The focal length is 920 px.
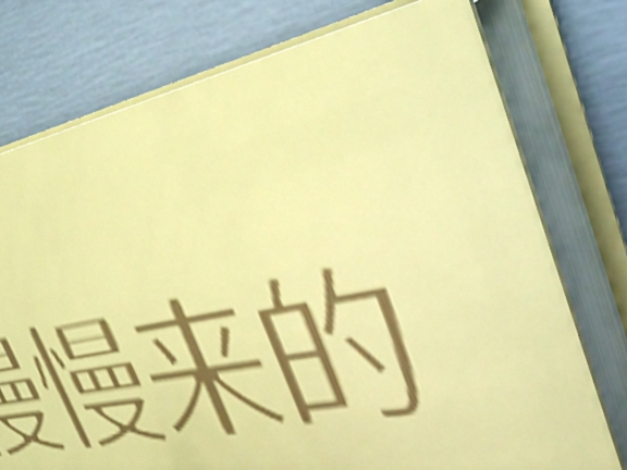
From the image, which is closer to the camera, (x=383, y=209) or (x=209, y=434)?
(x=383, y=209)

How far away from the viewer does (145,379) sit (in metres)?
0.132

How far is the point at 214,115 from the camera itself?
10.9cm

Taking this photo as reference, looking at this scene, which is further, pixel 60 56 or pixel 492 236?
pixel 60 56

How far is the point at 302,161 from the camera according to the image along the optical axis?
106 millimetres

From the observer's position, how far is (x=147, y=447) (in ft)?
0.450

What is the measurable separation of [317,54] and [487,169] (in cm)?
2.2

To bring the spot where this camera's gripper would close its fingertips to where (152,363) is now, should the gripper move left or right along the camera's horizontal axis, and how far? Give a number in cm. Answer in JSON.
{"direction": "left", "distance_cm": 2.1}

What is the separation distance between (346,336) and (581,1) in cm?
5.1

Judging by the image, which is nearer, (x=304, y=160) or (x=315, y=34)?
(x=304, y=160)

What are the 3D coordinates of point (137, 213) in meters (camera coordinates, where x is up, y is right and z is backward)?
(0.003, -0.023, -0.120)

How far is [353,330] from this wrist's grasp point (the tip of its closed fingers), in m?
0.017

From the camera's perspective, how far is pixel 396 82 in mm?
97

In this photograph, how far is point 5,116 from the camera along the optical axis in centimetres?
16.7

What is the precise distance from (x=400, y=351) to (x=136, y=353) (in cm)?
4.1

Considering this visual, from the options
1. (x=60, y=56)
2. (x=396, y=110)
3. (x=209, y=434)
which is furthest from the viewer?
(x=60, y=56)

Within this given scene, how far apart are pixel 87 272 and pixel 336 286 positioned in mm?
39

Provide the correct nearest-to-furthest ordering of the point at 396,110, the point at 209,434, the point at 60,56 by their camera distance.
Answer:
the point at 396,110 < the point at 209,434 < the point at 60,56

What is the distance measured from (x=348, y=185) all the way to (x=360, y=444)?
0.036 metres

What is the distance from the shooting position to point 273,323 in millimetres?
117

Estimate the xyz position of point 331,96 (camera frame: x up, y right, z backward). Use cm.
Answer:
(1.5, 0.2, -10.1)

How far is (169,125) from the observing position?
4.43 inches

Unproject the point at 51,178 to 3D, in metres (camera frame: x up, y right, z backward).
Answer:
(0.008, -0.036, -0.125)

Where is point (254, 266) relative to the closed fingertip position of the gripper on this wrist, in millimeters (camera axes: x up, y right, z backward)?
(6, -5, -19)

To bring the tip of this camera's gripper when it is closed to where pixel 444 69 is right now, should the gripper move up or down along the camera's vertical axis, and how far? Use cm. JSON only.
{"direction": "up", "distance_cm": 2.7}

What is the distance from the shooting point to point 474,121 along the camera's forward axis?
9.5 centimetres

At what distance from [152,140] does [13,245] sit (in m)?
0.033
